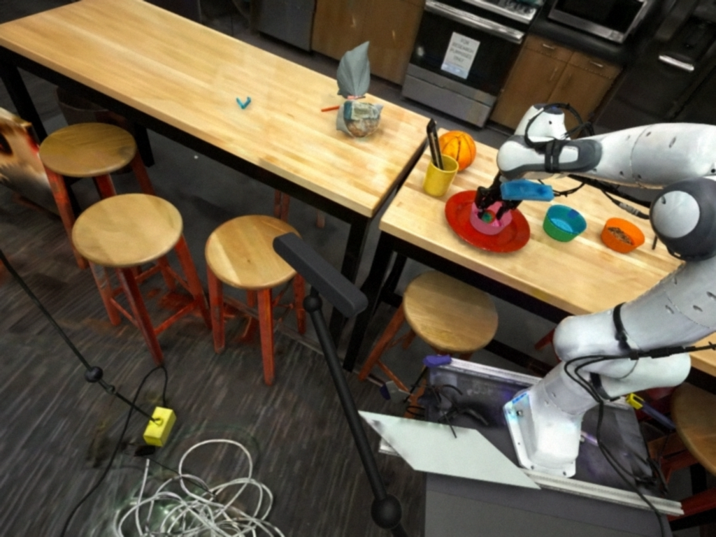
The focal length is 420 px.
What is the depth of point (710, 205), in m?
0.575
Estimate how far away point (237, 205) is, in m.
2.472
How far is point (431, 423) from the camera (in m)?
0.985
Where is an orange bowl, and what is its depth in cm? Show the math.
Pixel: (633, 232)
Edge pixels: (603, 228), (641, 244)
Span in pixels = √((641 - 603)² + (244 - 228)²) = 41 px
Real span ≈ 11.8 cm
Depth = focal length × real span / span in pixels = 420 × 11.8 / 41 = 120.9 cm
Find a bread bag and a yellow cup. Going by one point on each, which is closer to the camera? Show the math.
Bread bag: pixel (352, 64), depth ≈ 138.6 cm
Yellow cup: pixel (440, 177), depth ≈ 124.7 cm
Compare the depths: 124.7 < 138.6
Closer: yellow cup
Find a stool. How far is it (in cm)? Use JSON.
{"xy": [121, 234], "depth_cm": 139.7}
